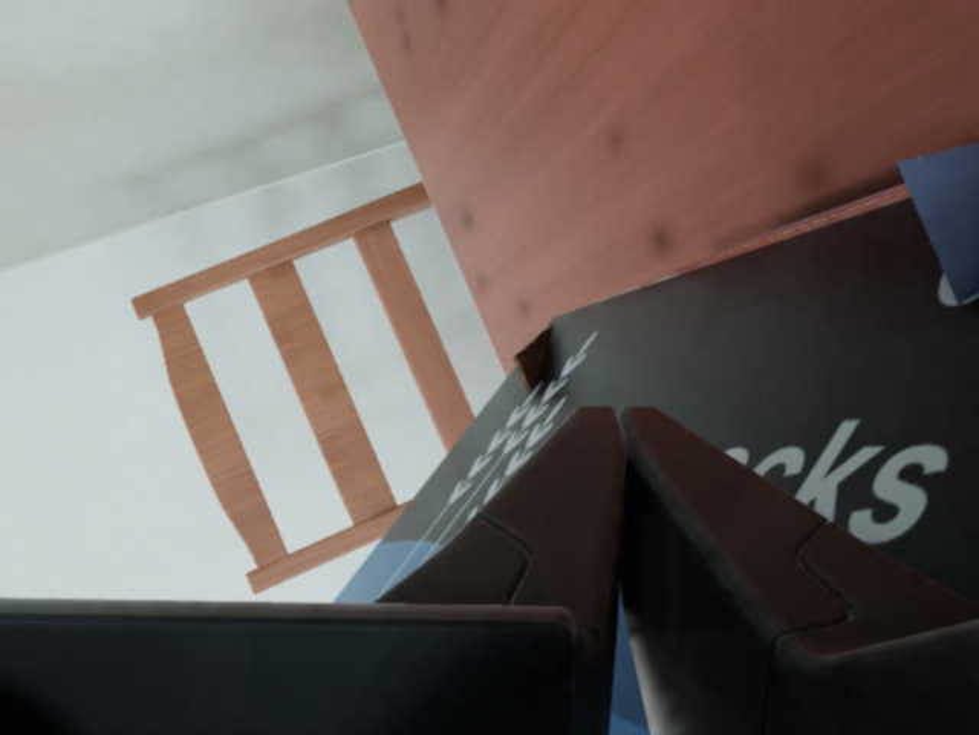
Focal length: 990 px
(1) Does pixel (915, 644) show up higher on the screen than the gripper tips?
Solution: no
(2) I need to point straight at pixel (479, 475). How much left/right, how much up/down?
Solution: left 0.021 m; down 0.074 m
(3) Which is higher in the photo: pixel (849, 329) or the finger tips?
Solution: pixel (849, 329)
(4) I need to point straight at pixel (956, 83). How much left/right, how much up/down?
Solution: right 0.100 m; up 0.017 m
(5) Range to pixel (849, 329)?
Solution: around 0.150 m
